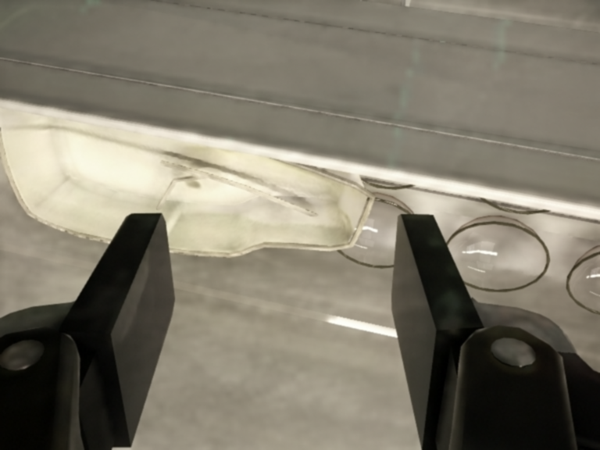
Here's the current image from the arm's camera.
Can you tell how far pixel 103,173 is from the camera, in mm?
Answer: 279
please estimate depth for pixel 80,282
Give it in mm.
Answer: 346
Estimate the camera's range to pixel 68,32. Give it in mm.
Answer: 201
